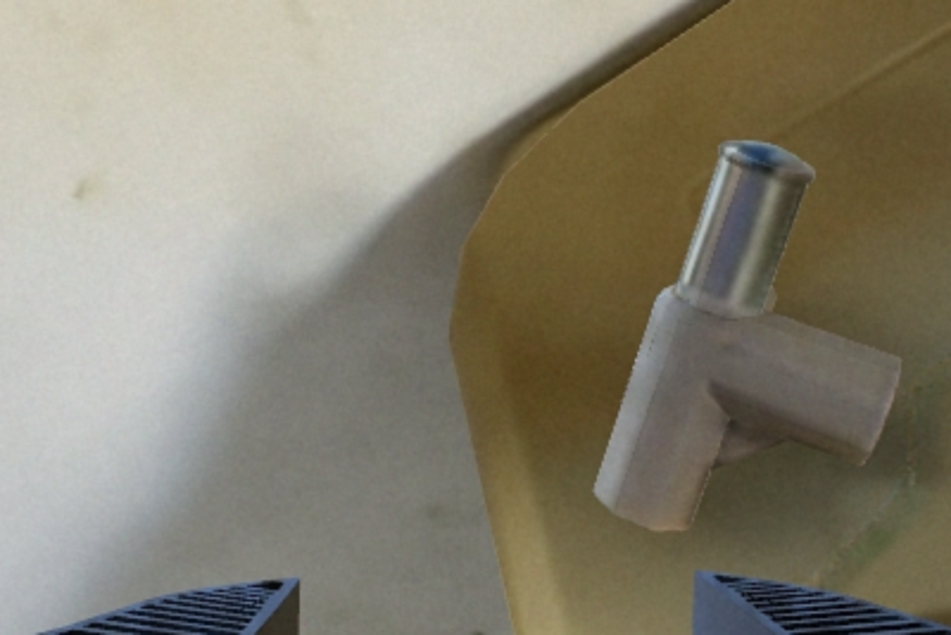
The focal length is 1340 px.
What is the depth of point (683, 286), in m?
0.320
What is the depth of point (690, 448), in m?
0.322
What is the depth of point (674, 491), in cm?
32.5
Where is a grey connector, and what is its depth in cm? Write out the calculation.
Pixel: (690, 362)
Edges: (649, 316), (893, 398)
Size in pixels = √((893 − 649)² + (398 − 316)²) = 257 px
Actual size ≈ 5.8 cm
Depth = focal length × actual size / size in pixels = 1340 × 5.8 / 257 = 30.2 cm
